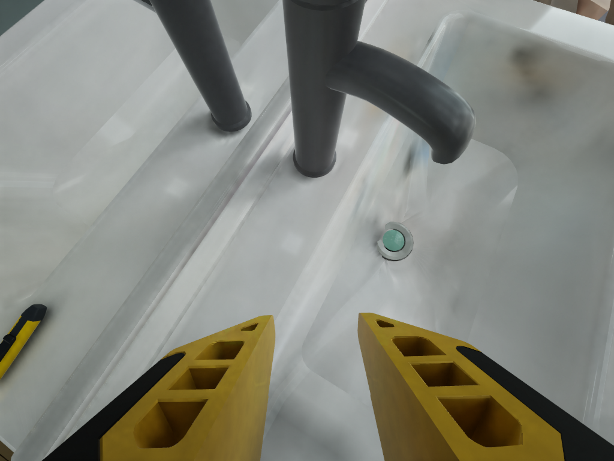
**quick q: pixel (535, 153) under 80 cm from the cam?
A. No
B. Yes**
B. Yes

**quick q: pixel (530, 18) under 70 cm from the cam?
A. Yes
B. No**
A. Yes

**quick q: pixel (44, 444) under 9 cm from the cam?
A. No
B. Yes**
A. No

